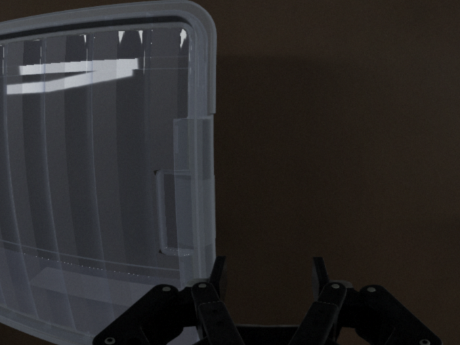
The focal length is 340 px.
Gripper needs to face point (276, 278). What's the shift across and up/down? Reply in plain English.
Shift 11 mm right and 163 mm down.
left/right distance from the fingertips to the clear box lid located at (85, 245)
Reply in plain English.
My estimate is 197 mm left.
where's point (320, 144) from the tool tip, lateral vertical and depth
Reply in plain English.
I'd say 71 mm right, 47 mm up and 274 mm forward.
Measure the sideways offset of point (247, 194) from the jaws. Reply in plain English.
Probably 31 mm left.
Camera-to-clear box lid located at (85, 245) range? Reply in plain English.
The camera is 312 mm from the clear box lid located at (85, 245).
How far ahead, along the approach direction, is point (276, 278) from the gripper fingers? Reply in plain English.
Something like 274 mm.
Report the distance point (247, 194) lies ahead of the fingertips along the gripper's heading. Reply in plain English.
274 mm from the fingertips.
